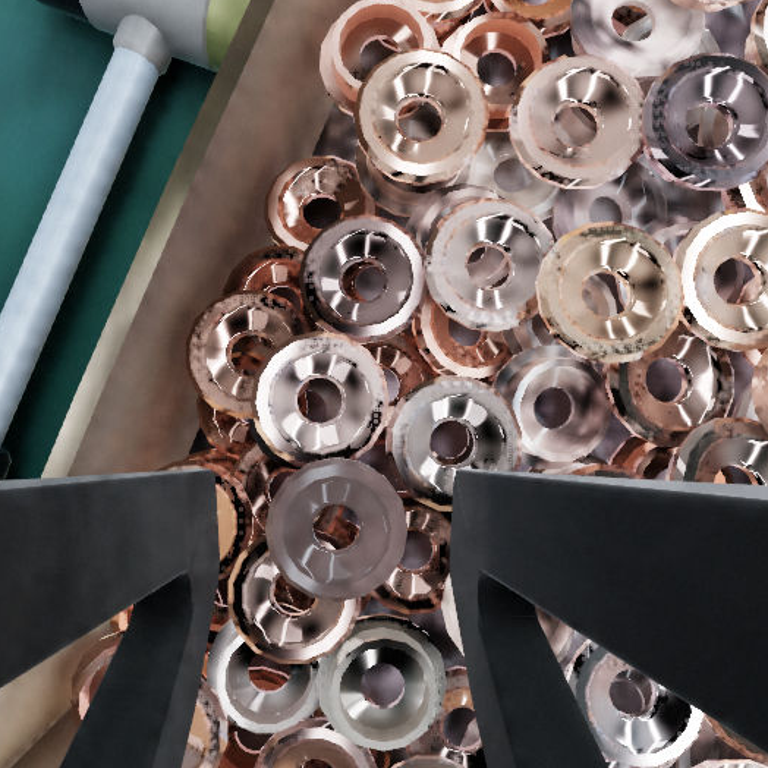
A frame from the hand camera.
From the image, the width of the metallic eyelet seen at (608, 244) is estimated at 21 mm.
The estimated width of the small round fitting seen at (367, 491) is 21 mm.
